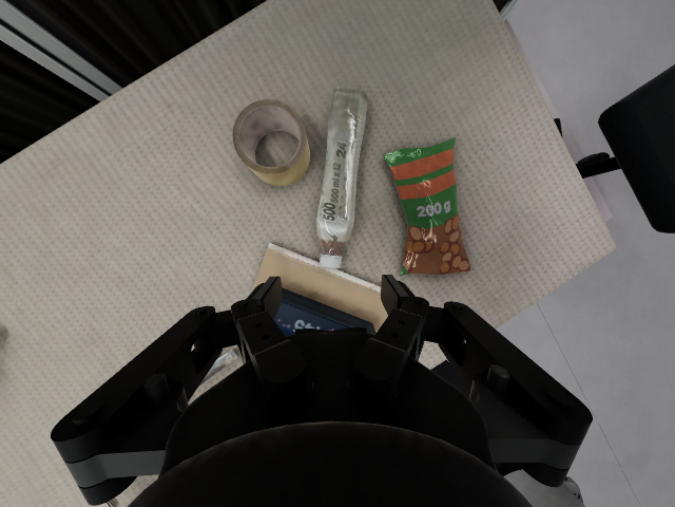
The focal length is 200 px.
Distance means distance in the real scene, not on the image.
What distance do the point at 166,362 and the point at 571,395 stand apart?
12.5 cm

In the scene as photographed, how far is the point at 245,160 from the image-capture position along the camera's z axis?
244 millimetres

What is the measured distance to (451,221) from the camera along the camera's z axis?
0.28 m

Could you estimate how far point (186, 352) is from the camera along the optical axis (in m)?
0.08

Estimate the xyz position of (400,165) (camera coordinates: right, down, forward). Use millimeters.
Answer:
(91, -127, 287)

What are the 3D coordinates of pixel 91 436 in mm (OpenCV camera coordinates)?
(-60, 44, 48)

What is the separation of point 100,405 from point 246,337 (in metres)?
0.04

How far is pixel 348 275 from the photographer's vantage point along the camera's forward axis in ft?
0.98

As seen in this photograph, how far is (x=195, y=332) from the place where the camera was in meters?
0.08

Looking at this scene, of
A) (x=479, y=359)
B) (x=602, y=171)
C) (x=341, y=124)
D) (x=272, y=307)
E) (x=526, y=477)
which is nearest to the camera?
(x=479, y=359)

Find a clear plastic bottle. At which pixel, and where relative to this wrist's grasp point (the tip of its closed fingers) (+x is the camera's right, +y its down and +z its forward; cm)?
(340, 204), offset (0.8, -8.8, 10.2)

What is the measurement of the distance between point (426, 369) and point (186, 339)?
0.297 feet

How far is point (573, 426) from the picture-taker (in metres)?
0.05

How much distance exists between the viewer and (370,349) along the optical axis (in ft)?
0.21

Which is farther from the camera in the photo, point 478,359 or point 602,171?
point 602,171

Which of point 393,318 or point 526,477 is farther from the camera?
point 526,477

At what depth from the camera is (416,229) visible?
28.6 cm

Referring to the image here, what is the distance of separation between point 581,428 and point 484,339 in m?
0.03
